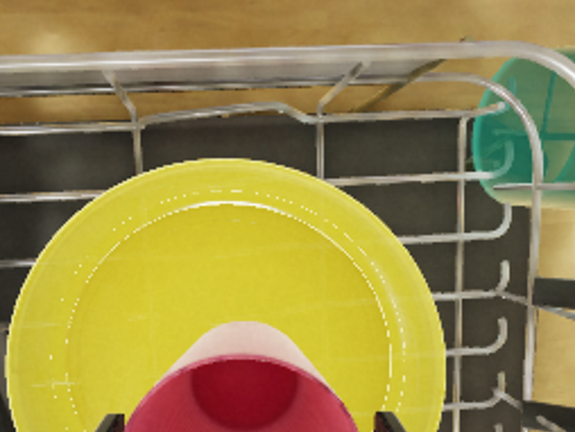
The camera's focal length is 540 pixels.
**Question:** Work out how far the surface at (392, 71) is from the camera's viewpoint. No need to be exact.
**Answer:** around 24 centimeters

**Question:** From this vantage point, how far off is the surface at (354, 37)? No need to be exact.
**Answer:** around 32 centimeters

**Question:** how much further back is the surface at (114, 7) compared to the surface at (91, 62)
No need to be exact.
**Answer:** around 12 centimeters

**Question:** Determine the distance from the surface at (354, 37) to the surface at (84, 157). No need to be exact.
**Answer:** around 16 centimeters

